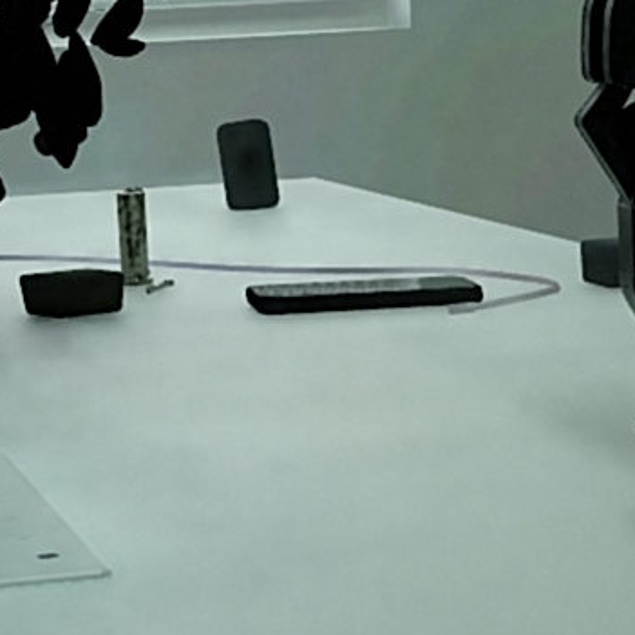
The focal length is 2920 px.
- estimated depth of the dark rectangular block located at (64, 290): 1.9 metres
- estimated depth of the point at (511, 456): 1.3 metres
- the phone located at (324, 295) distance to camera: 1.9 metres
